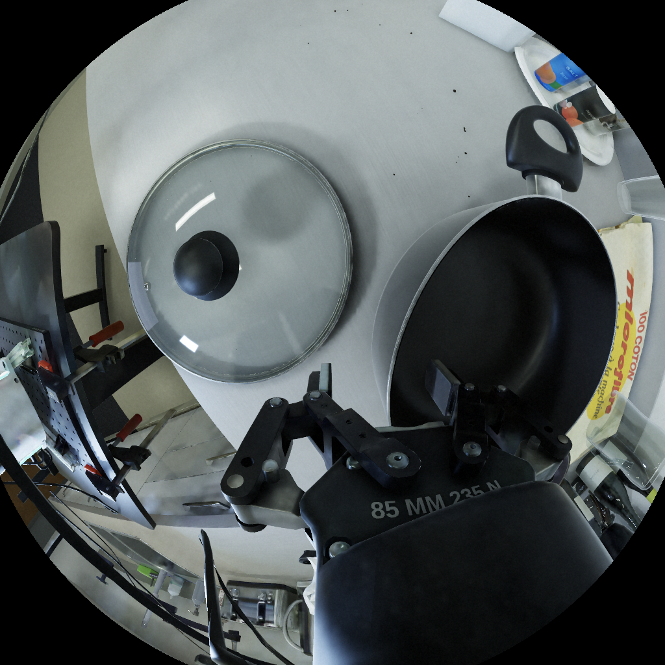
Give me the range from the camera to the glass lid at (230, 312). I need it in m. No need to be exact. 0.20 m.
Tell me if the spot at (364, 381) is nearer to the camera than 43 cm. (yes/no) Yes.
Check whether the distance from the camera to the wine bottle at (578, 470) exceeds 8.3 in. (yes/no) Yes.
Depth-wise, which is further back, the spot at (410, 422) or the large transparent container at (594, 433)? The large transparent container at (594, 433) is the more distant one.
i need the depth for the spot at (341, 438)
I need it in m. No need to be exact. Somewhere near 0.08 m.
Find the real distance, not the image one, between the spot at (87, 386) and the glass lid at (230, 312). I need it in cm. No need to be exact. My estimate is 38 cm.
